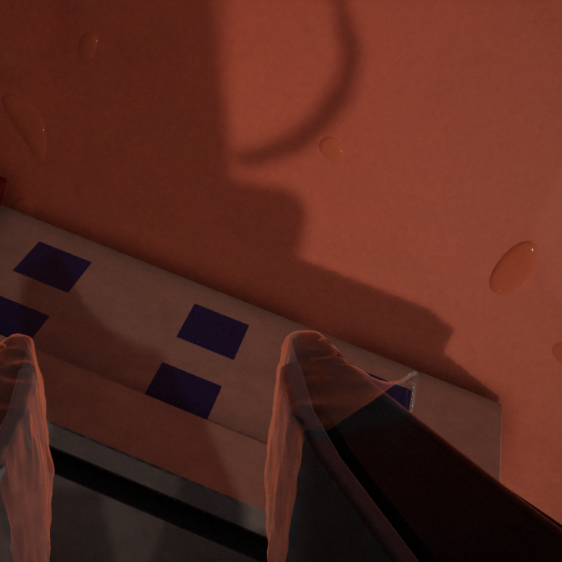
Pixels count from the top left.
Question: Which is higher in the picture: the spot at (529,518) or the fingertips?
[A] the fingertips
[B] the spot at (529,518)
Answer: [A] the fingertips

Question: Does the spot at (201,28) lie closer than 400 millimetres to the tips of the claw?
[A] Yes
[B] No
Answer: [A] Yes

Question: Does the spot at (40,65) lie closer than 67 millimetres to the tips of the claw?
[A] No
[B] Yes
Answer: [A] No

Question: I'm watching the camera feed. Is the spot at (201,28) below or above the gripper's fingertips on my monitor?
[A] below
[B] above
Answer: [B] above

